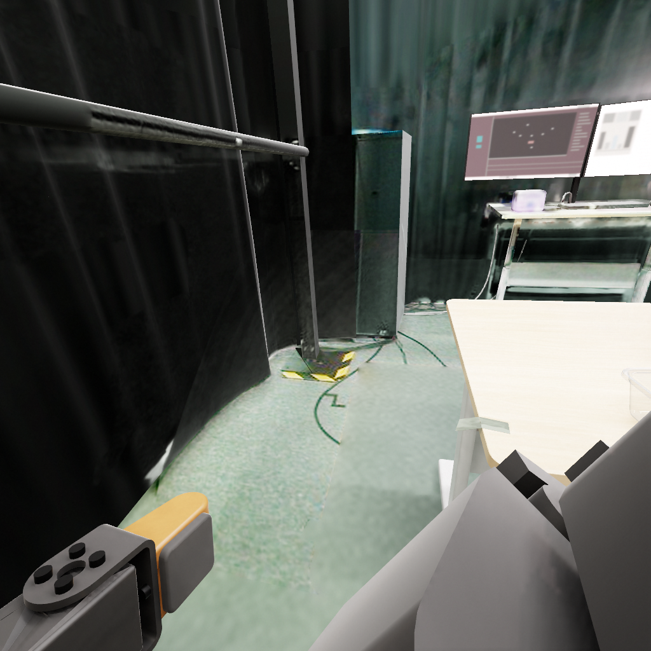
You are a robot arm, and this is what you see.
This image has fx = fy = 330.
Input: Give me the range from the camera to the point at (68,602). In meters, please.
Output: 0.081 meters.
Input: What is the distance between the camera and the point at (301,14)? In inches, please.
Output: 54.0 inches.
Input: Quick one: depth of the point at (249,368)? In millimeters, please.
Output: 1576 millimeters.
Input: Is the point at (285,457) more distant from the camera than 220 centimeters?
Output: No.
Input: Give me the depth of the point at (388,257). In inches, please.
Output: 70.1 inches.
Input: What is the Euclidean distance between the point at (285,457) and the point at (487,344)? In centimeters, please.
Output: 86.1 centimeters.
